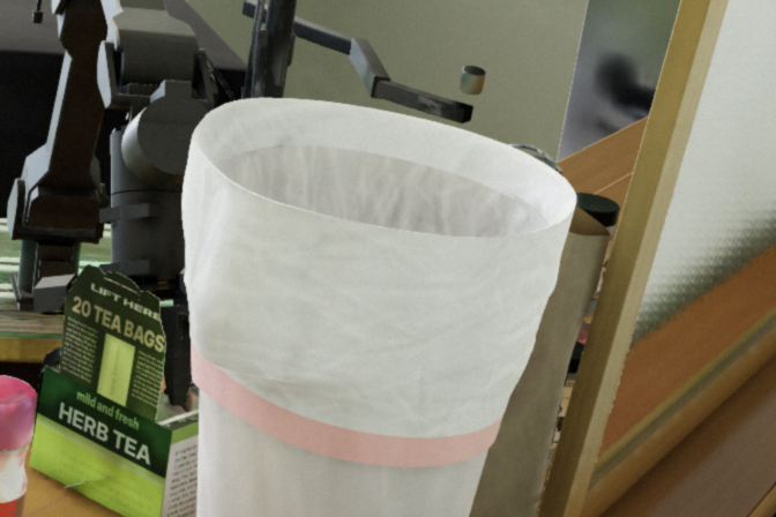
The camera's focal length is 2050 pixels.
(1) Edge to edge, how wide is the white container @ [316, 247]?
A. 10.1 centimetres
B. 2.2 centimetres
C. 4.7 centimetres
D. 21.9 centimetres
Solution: D. 21.9 centimetres
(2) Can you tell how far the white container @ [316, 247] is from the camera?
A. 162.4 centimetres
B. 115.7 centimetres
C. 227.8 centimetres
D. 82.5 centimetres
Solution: B. 115.7 centimetres
